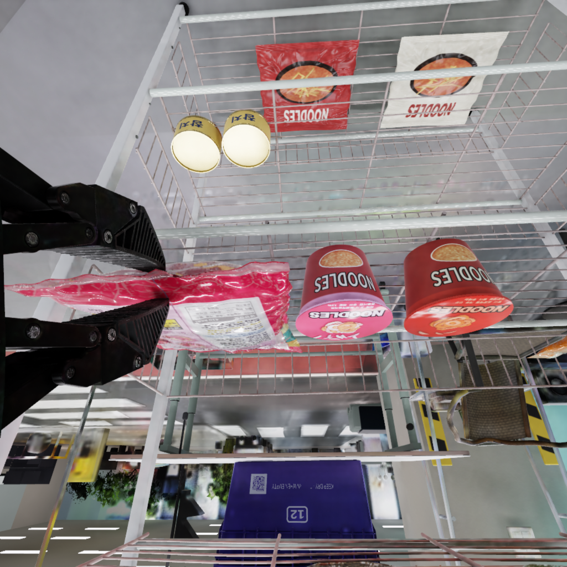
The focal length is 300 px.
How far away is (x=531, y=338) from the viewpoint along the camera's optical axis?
3.709 feet

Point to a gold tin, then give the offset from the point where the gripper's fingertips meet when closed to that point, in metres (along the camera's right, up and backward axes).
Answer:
(241, 127), offset (0.020, 0.229, -0.244)

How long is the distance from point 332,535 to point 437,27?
144.8 centimetres

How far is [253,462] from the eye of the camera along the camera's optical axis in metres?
1.150

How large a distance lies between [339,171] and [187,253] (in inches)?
22.82

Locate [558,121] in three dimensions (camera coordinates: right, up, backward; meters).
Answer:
(0.734, 0.431, -0.805)

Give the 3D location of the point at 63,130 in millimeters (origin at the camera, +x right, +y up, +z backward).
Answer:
(-594, 413, -819)

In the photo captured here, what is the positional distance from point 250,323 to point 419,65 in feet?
2.205

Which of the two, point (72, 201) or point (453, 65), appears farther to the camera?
point (453, 65)

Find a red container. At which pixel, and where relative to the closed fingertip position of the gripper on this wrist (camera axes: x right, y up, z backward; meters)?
[443,307], offset (0.222, -0.019, -0.071)

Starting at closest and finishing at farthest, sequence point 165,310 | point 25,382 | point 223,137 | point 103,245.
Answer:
point 25,382 < point 103,245 < point 165,310 < point 223,137

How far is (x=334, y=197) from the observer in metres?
1.025

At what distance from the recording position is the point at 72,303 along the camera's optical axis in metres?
0.207

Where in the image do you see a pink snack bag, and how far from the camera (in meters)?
(247, 316), 0.214 meters

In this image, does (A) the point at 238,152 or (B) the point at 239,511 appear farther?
(B) the point at 239,511

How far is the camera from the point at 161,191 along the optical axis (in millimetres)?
1000

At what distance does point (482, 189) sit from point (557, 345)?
0.852m

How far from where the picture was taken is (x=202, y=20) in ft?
1.823

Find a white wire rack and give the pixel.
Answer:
(111, 165)

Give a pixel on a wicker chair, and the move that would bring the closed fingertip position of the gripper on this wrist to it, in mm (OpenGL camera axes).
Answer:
(485, 416), offset (956, -576, -1114)

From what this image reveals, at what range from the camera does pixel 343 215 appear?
109.7 centimetres

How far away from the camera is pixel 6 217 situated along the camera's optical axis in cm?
10.3
